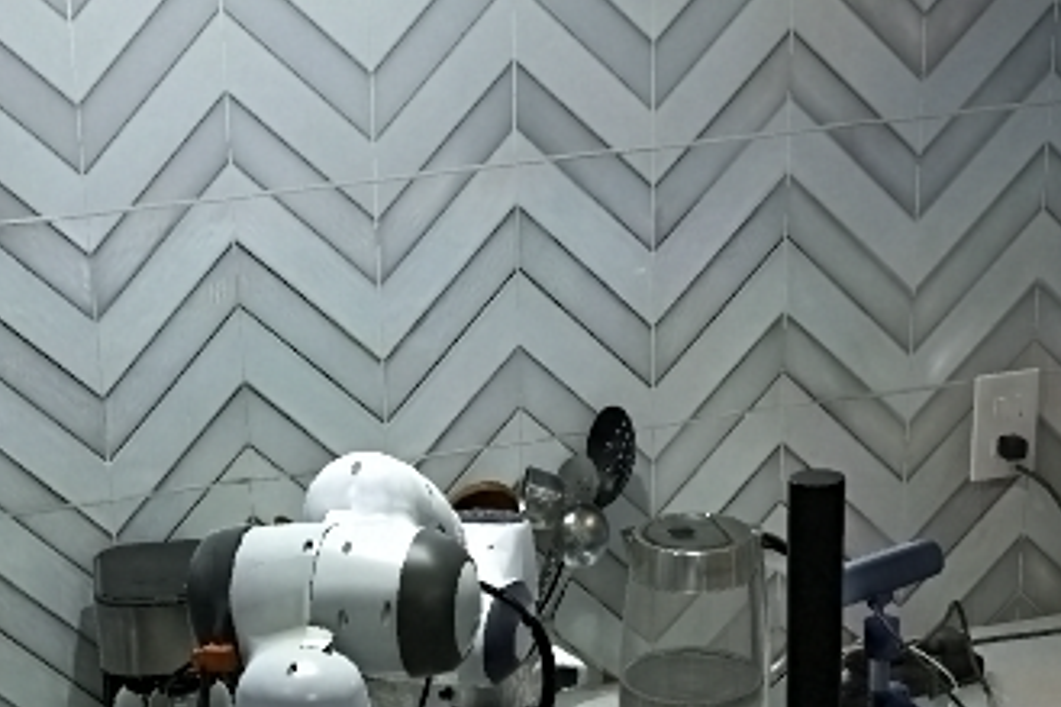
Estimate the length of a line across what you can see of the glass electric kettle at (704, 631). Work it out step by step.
Actual size ~ 15.4 cm
Endpoints: (622, 631), (769, 631)
Apparent size = 769 - 622 = 147 px
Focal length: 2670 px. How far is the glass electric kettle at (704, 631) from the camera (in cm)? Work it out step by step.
Depth = focal length * actual size / apparent size = 2670 * 15.4 / 147 = 279.7 cm
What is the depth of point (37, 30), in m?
2.569
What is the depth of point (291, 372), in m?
2.767
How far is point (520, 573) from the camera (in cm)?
234.8
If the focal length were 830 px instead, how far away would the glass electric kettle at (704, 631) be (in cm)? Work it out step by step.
Depth = focal length * actual size / apparent size = 830 * 15.4 / 147 = 87.0 cm
